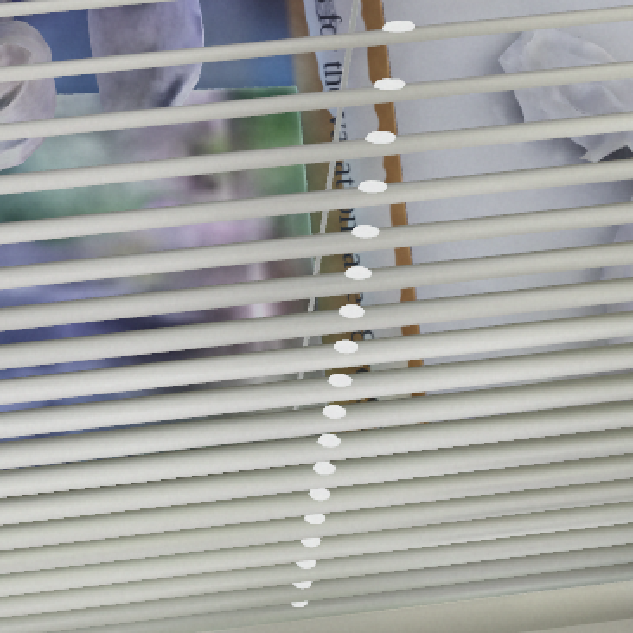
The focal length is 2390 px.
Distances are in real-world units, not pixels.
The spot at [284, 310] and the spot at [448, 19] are 16.1 cm apart.
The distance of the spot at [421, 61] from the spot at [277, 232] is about 12.1 cm.
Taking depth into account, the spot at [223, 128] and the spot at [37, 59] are 10.1 cm apart.
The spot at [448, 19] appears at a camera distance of 86.5 cm.
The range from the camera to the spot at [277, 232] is 76.9 cm.
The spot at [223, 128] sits 78.2 cm from the camera.
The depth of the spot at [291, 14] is 80.5 cm.
